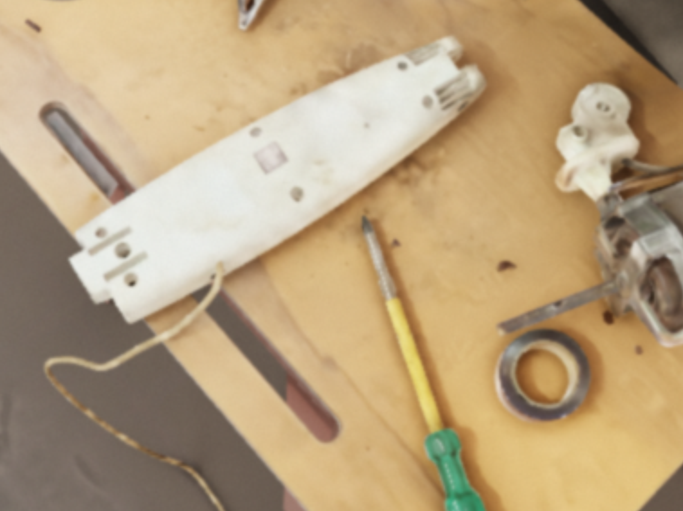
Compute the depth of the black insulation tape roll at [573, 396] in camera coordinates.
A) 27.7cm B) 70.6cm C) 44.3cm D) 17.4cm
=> B
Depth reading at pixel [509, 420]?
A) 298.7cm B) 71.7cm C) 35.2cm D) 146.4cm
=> B
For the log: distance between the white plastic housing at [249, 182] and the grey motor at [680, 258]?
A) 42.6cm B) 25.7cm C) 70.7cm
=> B
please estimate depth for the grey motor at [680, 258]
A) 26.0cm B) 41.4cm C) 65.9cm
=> C
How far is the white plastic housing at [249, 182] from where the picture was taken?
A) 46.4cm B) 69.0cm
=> B
